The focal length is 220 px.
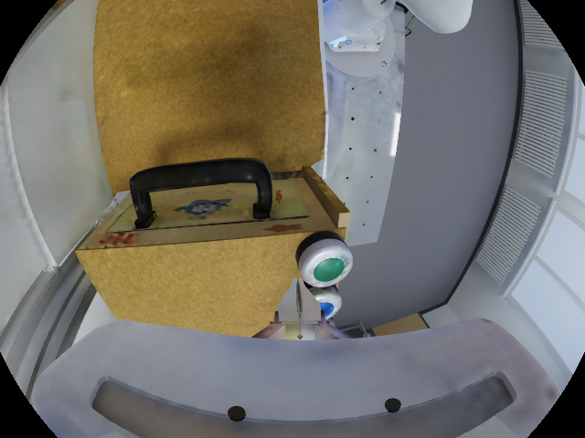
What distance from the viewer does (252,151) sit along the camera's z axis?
16.77 inches

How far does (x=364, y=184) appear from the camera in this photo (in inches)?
29.15

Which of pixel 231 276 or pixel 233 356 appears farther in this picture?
pixel 231 276

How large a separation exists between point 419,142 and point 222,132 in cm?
174.4

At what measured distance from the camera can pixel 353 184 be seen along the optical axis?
28.83 inches

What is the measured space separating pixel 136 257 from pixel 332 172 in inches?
23.60

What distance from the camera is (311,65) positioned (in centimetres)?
35.8

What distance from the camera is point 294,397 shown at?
0.171 ft

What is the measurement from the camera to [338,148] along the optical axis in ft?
2.157

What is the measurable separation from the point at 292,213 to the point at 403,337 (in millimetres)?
256

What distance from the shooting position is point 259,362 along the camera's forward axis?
6.8 cm

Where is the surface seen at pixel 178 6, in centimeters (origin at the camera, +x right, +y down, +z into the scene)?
(-21.6, -40.4, 24.0)

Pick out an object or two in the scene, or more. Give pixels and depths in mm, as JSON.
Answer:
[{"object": "drawer", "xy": [249, 195], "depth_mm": 380}, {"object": "green button lens", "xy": [331, 265], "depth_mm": 258}]

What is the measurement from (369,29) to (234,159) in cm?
46.9

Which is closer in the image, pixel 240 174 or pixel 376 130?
pixel 240 174

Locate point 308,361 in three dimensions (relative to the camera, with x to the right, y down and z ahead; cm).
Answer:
(0.6, 5.2, 6.8)

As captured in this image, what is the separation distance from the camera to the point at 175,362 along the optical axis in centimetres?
6.2

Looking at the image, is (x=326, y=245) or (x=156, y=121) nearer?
(x=326, y=245)
